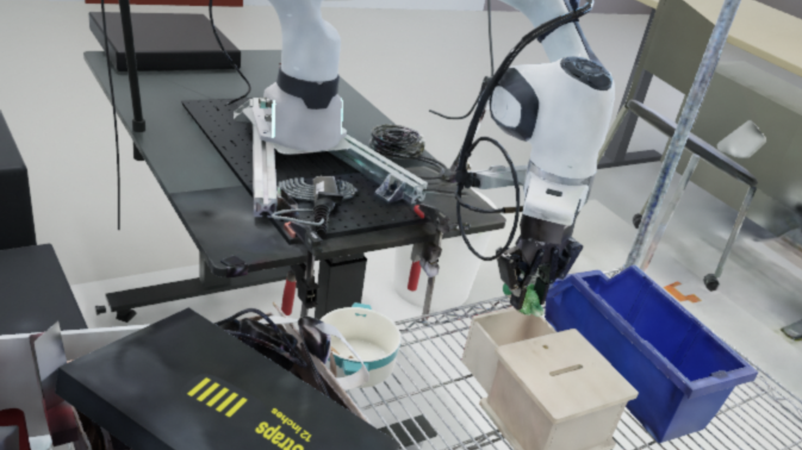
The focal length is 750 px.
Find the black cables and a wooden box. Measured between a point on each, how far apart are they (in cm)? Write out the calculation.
Black cables: pixel (277, 329), depth ~ 83.3 cm
Wooden box: pixel (583, 400), depth ~ 100.6 cm
Gap across the image ~ 38.4 cm
Depth gap = 100.6 - 83.3 = 17.3 cm
Total distance = sqrt(gap across the image**2 + depth gap**2) = sqrt(38.4**2 + 17.3**2) = 42.1 cm
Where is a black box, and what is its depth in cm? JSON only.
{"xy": [273, 443], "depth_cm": 65.2}
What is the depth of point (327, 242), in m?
1.342
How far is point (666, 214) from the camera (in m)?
2.560
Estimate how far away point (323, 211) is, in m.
1.349
